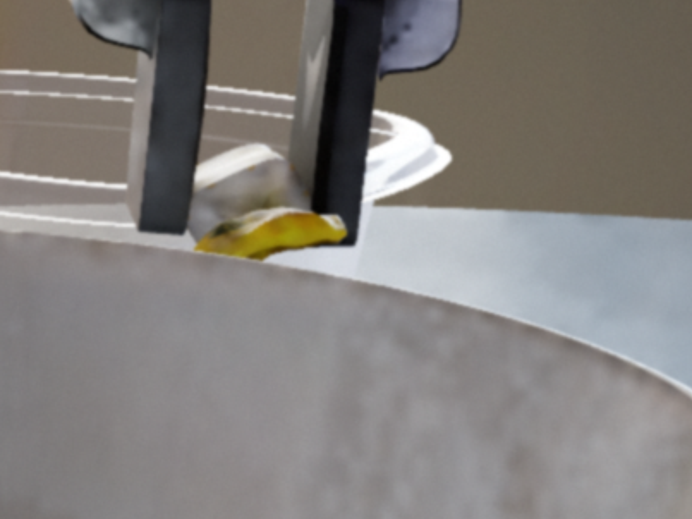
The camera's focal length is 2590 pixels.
The range from the camera to the point at 404,12 is 0.367 metres.
The sweet seen at 232,188 appears at a camera distance of 0.365 metres.
The distance separating the point at 280,332 and the point at 62,451 is roughly 0.032 metres.
The distance between the lens and the point at 280,332 is 0.322 metres.
In this image, the depth of the point at 196,18 is roughly 0.358 metres.
